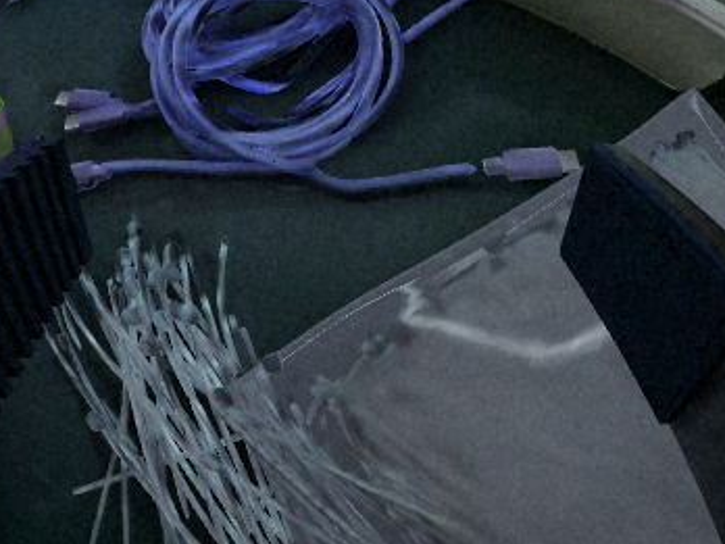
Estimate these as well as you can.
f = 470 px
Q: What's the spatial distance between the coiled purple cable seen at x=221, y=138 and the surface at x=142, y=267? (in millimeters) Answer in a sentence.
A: The real-world distance between the coiled purple cable seen at x=221, y=138 and the surface at x=142, y=267 is approximately 48mm.
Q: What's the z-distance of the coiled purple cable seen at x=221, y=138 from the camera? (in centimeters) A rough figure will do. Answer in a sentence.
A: The coiled purple cable seen at x=221, y=138 lies at roughly 14cm from the camera.
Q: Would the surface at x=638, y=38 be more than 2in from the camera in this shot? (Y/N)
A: Y
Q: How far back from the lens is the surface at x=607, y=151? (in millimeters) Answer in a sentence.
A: In camera coordinates, the surface at x=607, y=151 has a depth of 70mm.
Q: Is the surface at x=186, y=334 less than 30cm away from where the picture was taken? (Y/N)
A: Y
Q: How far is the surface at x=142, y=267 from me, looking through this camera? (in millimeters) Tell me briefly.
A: The surface at x=142, y=267 sits 136mm from the camera.
